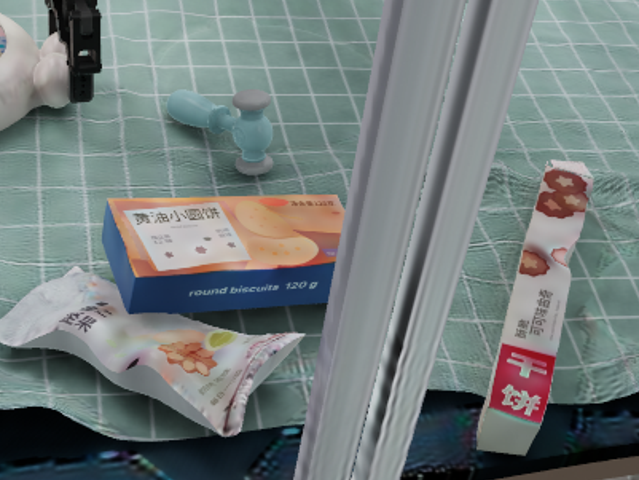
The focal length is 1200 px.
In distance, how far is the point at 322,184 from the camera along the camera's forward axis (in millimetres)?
1079

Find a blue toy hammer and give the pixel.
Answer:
[250,126]

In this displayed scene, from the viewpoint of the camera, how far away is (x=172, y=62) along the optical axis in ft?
3.964

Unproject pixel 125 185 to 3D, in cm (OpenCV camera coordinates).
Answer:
(-17.2, -4.8, 105.5)

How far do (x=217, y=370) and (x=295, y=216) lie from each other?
175 millimetres

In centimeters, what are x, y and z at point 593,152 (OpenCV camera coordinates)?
(26.9, -8.6, 119.0)

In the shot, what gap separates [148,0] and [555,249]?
0.535m

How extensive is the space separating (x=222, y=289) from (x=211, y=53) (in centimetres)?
39.2

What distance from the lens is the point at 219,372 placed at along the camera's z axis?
0.854 m

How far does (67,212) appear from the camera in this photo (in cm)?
101.9

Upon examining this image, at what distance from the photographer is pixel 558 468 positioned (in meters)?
0.913

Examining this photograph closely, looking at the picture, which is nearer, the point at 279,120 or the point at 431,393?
the point at 431,393

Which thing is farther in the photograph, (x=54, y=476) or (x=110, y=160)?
(x=110, y=160)

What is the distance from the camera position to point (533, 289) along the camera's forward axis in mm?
963

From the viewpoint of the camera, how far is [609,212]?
3.686ft

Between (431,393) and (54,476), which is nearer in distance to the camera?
(54,476)

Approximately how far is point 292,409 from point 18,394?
0.200 m

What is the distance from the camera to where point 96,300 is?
91.5 cm

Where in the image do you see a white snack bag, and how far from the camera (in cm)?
(171, 346), 86.3 cm
